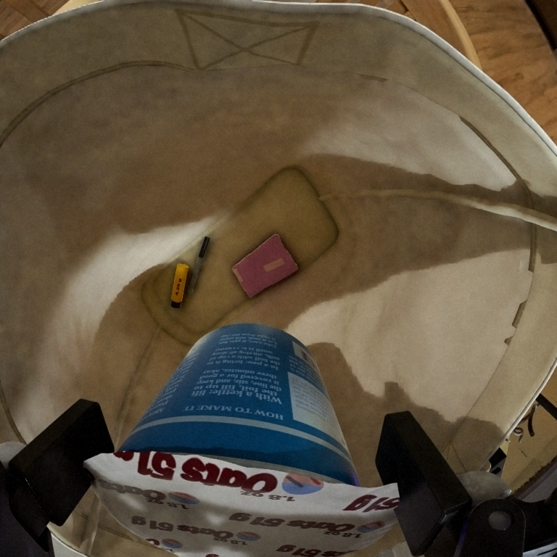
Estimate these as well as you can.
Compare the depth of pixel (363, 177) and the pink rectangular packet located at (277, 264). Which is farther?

the pink rectangular packet located at (277, 264)

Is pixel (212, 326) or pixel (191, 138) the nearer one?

pixel (191, 138)

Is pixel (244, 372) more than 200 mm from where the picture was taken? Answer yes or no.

no

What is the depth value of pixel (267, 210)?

360 mm

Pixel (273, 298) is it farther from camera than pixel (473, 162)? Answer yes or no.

yes

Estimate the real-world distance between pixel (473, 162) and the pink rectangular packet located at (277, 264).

304 mm

